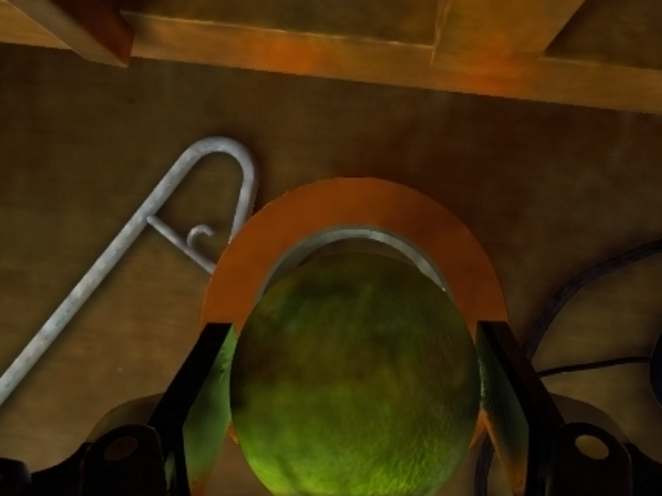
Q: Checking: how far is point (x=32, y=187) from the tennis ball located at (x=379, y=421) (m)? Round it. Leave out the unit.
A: 0.23
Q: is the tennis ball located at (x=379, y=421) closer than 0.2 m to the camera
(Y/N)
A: Y
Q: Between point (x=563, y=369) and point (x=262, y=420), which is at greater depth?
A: point (x=563, y=369)
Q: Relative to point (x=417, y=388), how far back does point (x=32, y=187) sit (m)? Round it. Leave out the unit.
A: 0.15
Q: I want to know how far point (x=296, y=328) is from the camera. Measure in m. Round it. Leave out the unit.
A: 0.10
